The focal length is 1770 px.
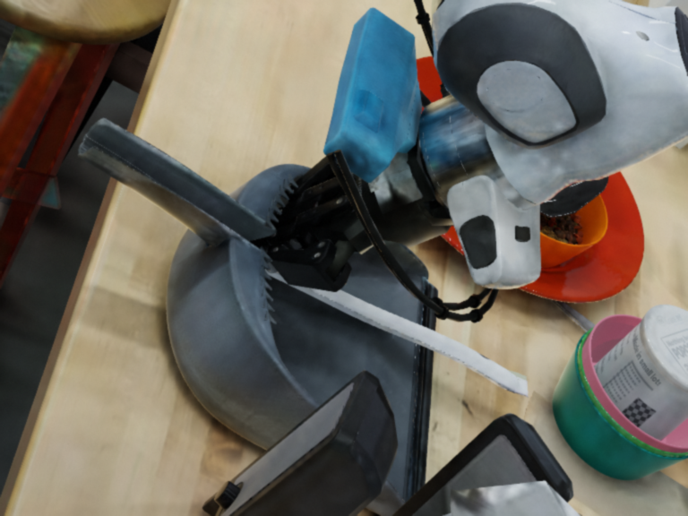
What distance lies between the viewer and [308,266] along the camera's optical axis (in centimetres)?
114.4

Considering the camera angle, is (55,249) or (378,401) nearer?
(378,401)

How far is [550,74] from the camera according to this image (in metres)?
1.001

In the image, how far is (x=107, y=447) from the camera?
1.091 m

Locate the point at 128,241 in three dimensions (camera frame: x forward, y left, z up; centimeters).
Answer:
(121.2, 14.8, 1.1)

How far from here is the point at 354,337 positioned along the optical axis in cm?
124.8

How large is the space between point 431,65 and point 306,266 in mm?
393

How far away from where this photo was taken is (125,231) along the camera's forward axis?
3.990 feet

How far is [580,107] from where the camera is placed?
3.359 feet

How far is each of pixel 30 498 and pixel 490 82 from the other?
361 millimetres

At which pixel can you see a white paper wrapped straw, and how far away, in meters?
(416, 331), 1.249 meters

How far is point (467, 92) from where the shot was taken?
3.350 ft

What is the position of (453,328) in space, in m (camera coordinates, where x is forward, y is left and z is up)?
(1.329, -0.082, -0.053)

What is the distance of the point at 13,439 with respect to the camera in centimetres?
233.2

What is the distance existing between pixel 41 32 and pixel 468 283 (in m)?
0.655

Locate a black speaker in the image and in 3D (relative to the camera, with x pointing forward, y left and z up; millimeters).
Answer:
(328, 463), at (962, 9, -112)

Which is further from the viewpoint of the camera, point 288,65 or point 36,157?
point 36,157

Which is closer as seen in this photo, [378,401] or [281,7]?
[378,401]

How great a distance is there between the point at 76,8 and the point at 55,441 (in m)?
0.858

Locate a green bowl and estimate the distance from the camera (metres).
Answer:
(587,417), 1.280 metres
